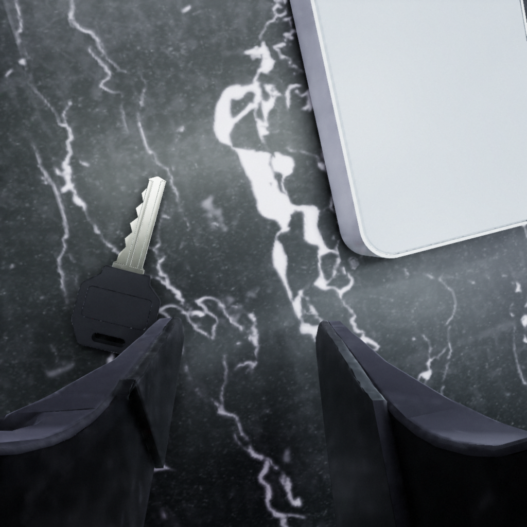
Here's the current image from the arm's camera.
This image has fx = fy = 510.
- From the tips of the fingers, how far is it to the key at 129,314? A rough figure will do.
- 5 centimeters
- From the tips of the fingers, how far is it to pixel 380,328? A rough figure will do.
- 6 centimeters
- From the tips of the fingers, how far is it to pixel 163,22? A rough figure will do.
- 10 centimeters
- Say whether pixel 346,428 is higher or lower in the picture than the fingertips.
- lower
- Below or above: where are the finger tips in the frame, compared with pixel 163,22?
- below
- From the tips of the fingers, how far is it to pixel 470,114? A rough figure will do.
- 9 centimeters
